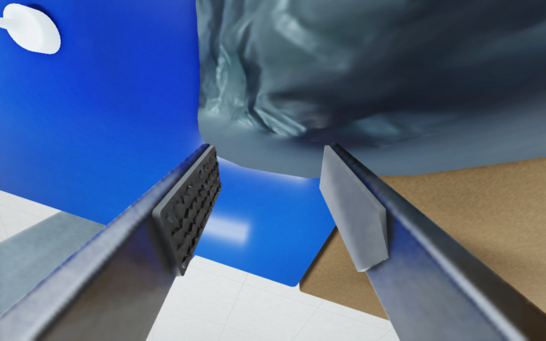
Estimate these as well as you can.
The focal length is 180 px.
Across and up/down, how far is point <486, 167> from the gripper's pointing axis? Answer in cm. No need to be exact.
The in-plane displacement from the gripper axis to point <486, 167> amounts to 21 centimeters to the right and 4 centimeters down.
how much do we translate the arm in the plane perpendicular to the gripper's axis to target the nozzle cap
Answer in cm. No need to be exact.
Lining up the fingers on the nozzle cap means moving them 20 centimeters to the left and 8 centimeters up.
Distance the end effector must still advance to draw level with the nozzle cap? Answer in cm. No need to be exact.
The fingertips would draw level with the nozzle cap after a forward move of 11 centimeters.
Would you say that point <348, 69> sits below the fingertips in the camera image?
No.
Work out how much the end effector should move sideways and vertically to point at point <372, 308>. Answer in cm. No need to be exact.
The in-plane displacement between the gripper axis and point <372, 308> amounts to 15 centimeters to the right and 26 centimeters down.
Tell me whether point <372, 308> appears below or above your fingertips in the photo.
In the photo, point <372, 308> is below the fingertips.
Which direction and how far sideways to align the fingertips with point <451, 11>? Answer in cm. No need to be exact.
The left/right displacement of point <451, 11> relative to the tool tip is 10 centimeters to the right.
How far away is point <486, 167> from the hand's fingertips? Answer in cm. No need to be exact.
Point <486, 167> lies roughly 22 centimeters from the fingertips.
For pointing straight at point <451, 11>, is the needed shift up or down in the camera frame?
Seen from the hand camera, aiming at point <451, 11> calls for a shift up.
